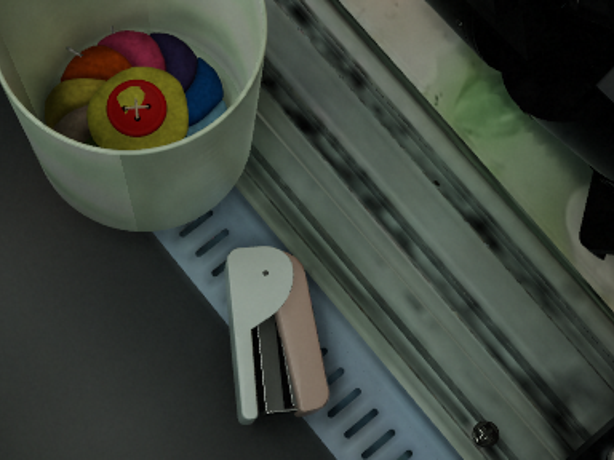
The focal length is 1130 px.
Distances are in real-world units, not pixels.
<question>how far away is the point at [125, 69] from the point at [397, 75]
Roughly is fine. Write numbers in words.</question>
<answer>Five inches</answer>
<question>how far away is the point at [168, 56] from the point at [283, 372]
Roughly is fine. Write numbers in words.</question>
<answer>Six inches</answer>
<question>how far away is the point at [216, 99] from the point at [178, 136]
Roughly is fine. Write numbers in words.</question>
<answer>One inch</answer>
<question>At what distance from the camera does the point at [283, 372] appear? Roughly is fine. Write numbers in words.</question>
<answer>Eighteen inches</answer>
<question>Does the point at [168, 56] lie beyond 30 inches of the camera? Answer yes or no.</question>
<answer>No</answer>
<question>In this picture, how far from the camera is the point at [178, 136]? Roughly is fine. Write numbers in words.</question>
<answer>Eighteen inches</answer>
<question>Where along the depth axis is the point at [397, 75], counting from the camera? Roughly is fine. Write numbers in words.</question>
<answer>Twenty inches</answer>
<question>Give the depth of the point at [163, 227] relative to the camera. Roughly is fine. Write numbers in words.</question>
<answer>Eighteen inches</answer>
